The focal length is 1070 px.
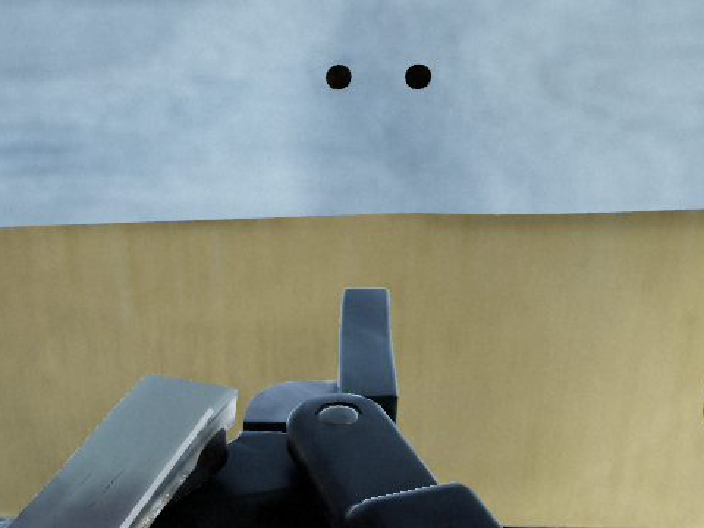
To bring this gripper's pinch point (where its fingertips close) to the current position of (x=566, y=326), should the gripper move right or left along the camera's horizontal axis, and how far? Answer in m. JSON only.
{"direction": "right", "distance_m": 0.035}

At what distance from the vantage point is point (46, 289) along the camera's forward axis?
1.063 ft

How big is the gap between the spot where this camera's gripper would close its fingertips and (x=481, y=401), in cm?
17.4

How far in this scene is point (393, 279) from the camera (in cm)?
32.2

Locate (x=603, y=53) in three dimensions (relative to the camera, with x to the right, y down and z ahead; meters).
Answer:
(0.066, -0.055, 0.285)

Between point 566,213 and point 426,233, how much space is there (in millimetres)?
41

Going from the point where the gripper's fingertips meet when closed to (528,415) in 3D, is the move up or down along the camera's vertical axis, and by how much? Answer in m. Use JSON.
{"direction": "down", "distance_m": 0.036}

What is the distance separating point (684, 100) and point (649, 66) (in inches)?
0.55

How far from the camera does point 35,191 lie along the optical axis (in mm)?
306

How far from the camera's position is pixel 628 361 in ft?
1.10

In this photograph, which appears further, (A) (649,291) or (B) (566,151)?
(A) (649,291)

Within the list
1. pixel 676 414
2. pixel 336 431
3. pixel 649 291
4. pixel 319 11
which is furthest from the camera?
pixel 676 414

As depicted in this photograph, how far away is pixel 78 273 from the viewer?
32.1cm

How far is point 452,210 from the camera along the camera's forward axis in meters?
0.31

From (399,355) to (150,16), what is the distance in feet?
0.42

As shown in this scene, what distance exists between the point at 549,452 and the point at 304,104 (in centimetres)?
14.4

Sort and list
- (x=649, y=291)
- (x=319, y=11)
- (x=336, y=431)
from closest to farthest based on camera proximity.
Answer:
(x=336, y=431) < (x=319, y=11) < (x=649, y=291)

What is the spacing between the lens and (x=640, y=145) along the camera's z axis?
296mm

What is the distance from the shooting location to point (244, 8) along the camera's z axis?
27.7cm

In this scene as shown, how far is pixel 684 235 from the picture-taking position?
314 mm

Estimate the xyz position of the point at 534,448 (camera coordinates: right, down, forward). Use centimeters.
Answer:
(6.0, 6.0, 35.2)

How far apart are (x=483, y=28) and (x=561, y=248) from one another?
0.238 feet

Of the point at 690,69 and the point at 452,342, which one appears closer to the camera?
the point at 690,69

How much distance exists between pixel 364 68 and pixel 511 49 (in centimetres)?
3.9

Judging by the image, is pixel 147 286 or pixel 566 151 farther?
pixel 147 286

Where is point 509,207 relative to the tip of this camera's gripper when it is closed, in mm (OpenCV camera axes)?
(14, -29, 133)

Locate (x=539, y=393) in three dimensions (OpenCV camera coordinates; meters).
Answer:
(0.059, 0.041, 0.341)
